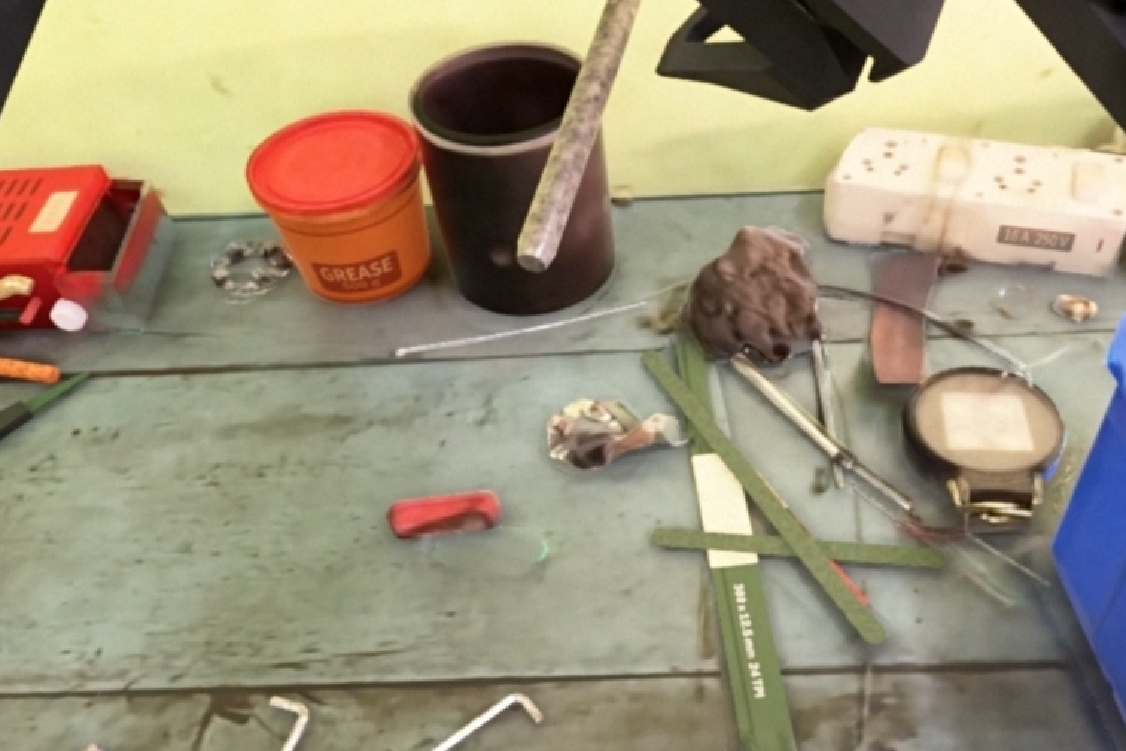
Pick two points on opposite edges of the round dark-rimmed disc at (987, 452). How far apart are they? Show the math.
Actual size ≈ 8.9 cm
Edge pixels: (901, 416), (1049, 478)
Size in pixels = √((1049 - 901)² + (478 - 416)²) = 160 px
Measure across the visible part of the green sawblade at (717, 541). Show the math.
Actual size ≈ 7.9 cm
Edge pixels: (652, 536), (790, 547)
Size in pixels = √((790 - 652)² + (547 - 536)²) = 138 px
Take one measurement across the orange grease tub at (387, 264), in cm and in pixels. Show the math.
Actual size ≈ 9.4 cm
Edge pixels: (296, 264), (427, 229)
Size in pixels = √((427 - 296)² + (264 - 229)²) = 136 px
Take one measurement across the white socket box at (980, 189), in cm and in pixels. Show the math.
Actual size ≈ 8.8 cm
Edge pixels: (972, 259), (986, 138)
Size in pixels = √((986 - 972)² + (259 - 138)²) = 122 px
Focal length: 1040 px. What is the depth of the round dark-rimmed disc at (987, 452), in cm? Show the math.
Depth = focal length · actual size / size in pixels = 1040 · 8.9 / 160 = 57.9 cm
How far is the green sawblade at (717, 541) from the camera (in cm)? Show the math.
Depth = focal length · actual size / size in pixels = 1040 · 7.9 / 138 = 59.5 cm
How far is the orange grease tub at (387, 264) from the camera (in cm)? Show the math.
Depth = focal length · actual size / size in pixels = 1040 · 9.4 / 136 = 71.9 cm
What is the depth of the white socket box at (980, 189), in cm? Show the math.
Depth = focal length · actual size / size in pixels = 1040 · 8.8 / 122 = 75.0 cm
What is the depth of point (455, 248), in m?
0.713
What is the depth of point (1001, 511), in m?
0.573
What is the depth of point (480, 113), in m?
0.733
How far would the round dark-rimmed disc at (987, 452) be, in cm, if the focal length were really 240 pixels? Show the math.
Depth = focal length · actual size / size in pixels = 240 · 8.9 / 160 = 13.3 cm
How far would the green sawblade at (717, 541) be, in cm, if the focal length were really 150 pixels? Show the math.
Depth = focal length · actual size / size in pixels = 150 · 7.9 / 138 = 8.6 cm
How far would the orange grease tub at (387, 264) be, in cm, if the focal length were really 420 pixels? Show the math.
Depth = focal length · actual size / size in pixels = 420 · 9.4 / 136 = 29.0 cm
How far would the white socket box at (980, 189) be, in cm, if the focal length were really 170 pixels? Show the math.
Depth = focal length · actual size / size in pixels = 170 · 8.8 / 122 = 12.3 cm
